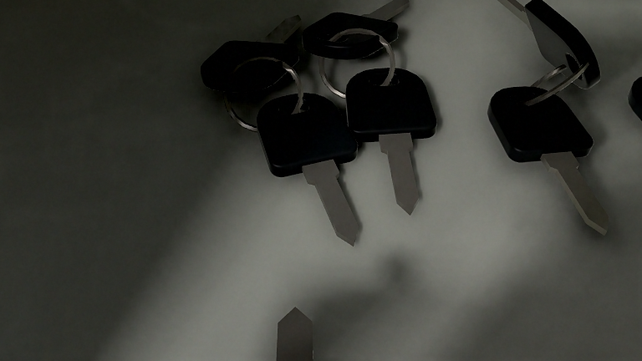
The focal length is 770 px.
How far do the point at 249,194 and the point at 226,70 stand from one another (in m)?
0.039

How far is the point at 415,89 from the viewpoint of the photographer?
0.673 feet

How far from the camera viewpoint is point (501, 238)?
177 millimetres

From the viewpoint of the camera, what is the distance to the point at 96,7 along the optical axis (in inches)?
9.60

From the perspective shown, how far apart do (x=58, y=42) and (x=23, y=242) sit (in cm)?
7.9

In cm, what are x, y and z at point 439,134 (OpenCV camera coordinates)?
(3.1, -1.2, 20.2)

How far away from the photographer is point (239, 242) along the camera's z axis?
175 mm

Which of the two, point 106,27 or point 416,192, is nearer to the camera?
point 416,192

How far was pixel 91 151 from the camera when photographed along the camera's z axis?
0.197m

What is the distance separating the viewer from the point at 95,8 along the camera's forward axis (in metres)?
0.244

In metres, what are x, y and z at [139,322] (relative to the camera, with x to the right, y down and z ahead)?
(-0.038, 0.030, 0.160)

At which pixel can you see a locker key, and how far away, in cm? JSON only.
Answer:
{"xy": [294, 334], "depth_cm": 11.4}

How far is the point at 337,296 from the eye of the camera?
0.165 meters

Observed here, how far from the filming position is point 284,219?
181 millimetres

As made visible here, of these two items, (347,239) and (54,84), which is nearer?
(347,239)

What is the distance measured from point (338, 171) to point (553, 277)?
0.182 feet

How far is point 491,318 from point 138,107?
0.360 feet

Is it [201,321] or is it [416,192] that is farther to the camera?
[416,192]
